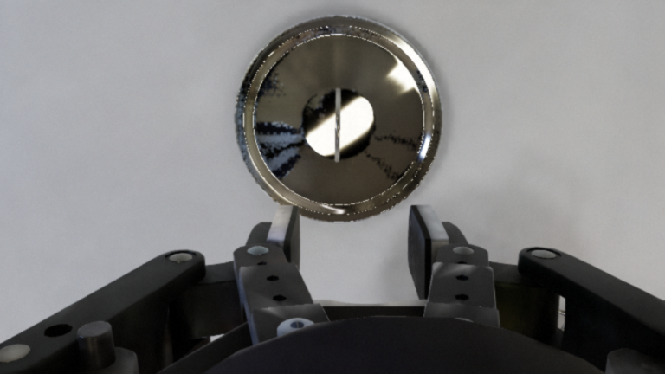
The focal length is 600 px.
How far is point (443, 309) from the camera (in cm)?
10.2
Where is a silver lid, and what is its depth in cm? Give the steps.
Position in the image: (338, 107)
Endpoints: (233, 119), (443, 119)
Apparent span = 443 - 233 = 210 px
Real span ~ 10.1 cm
Depth = focal length * real span / apparent span = 600 * 10.1 / 210 = 28.9 cm
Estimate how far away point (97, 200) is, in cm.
30.5
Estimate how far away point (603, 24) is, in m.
0.278
